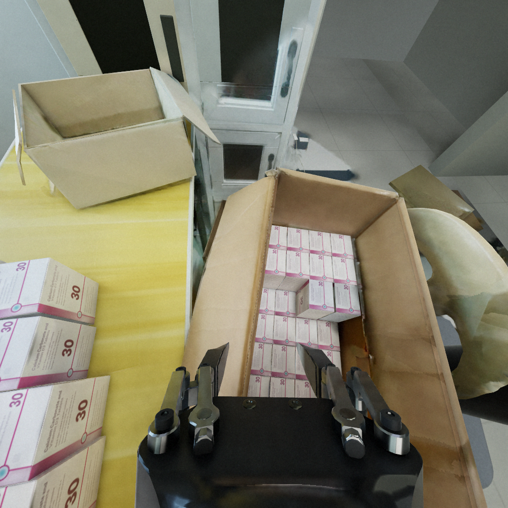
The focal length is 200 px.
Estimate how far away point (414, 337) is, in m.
0.276
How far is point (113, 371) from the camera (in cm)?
26.2
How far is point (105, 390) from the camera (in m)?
0.247
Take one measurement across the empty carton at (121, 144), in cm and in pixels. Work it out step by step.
True size ≈ 24.7 cm
Edges: (113, 72), (128, 195)
Apparent size = √((128 - 113)² + (195 - 72)²) = 124 px
